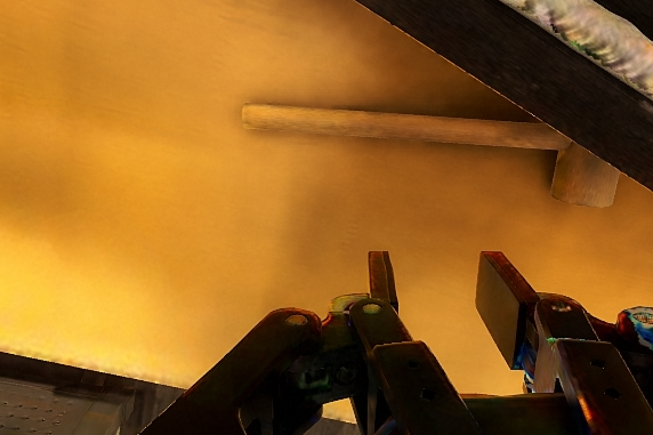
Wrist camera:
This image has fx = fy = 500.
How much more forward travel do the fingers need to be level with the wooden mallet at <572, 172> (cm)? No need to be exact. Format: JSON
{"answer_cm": 7}
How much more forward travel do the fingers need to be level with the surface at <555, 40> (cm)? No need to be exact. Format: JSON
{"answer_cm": 3}
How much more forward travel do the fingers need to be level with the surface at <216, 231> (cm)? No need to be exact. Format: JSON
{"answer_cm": 9}
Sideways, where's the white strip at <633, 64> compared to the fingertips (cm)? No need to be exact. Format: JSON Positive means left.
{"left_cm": -7}
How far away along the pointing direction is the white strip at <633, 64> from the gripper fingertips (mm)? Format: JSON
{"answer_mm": 24}
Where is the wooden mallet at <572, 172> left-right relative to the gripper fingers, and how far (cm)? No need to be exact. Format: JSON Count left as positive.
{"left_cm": -8}
